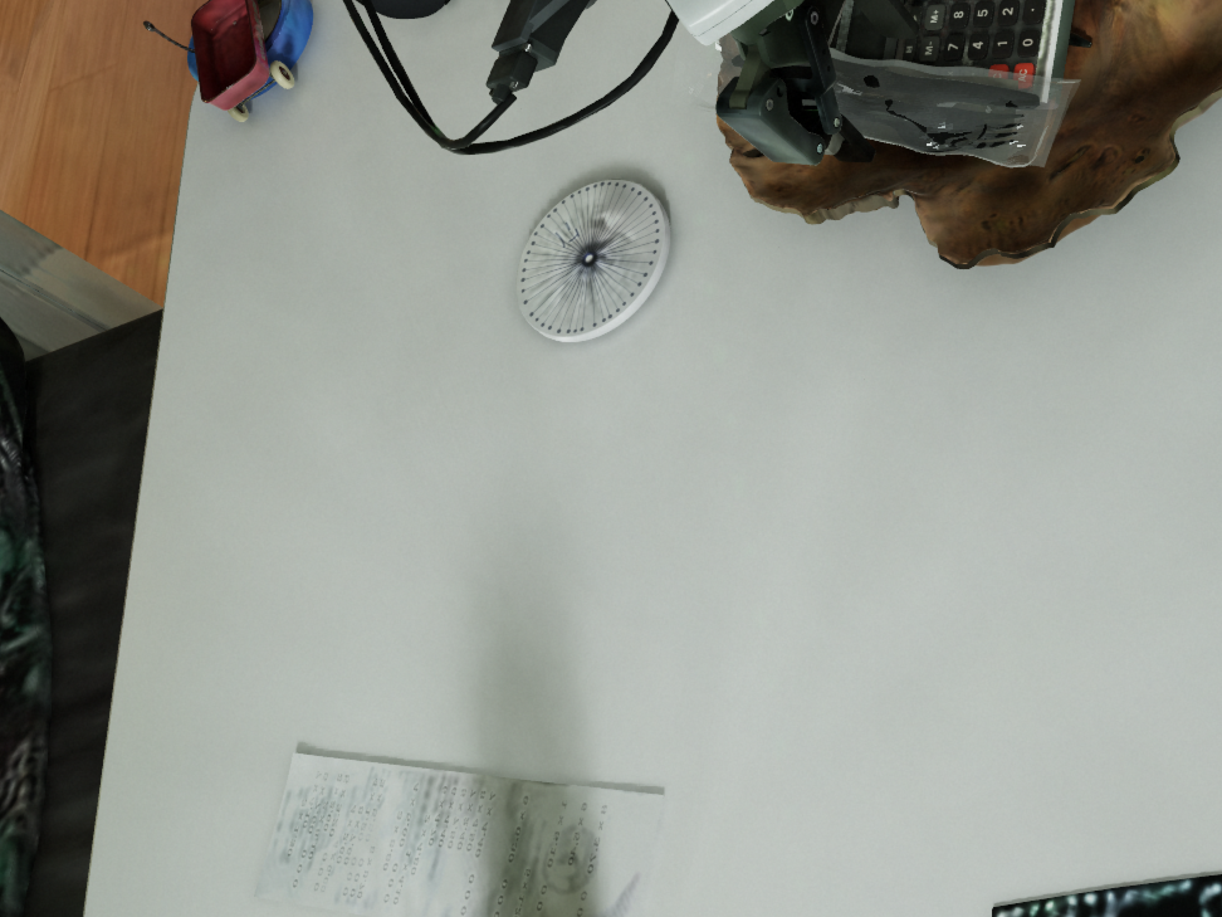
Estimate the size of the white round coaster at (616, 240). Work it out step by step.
Physical span ≈ 10.2 cm
Edges: (535, 329), (649, 192)
Span in pixels = √((649 − 535)² + (329 − 192)²) = 178 px
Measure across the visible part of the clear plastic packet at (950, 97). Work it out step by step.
Physical span ≈ 4.7 cm
Edges: (943, 154), (954, 66)
Span in pixels = √((954 − 943)² + (154 − 66)²) = 89 px
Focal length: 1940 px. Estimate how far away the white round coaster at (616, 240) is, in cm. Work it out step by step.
Depth = focal length × physical span ÷ span in pixels = 1940 × 10.2 ÷ 178 = 111.2 cm
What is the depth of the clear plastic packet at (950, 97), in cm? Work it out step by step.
Depth = focal length × physical span ÷ span in pixels = 1940 × 4.7 ÷ 89 = 102.4 cm
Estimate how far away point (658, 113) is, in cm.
115.1
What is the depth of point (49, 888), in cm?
142.9
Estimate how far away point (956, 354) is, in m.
0.966
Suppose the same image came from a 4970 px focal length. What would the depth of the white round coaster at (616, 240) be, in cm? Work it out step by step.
Depth = focal length × physical span ÷ span in pixels = 4970 × 10.2 ÷ 178 = 284.8 cm
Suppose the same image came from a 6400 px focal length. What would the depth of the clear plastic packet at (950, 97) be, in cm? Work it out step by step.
Depth = focal length × physical span ÷ span in pixels = 6400 × 4.7 ÷ 89 = 338.0 cm
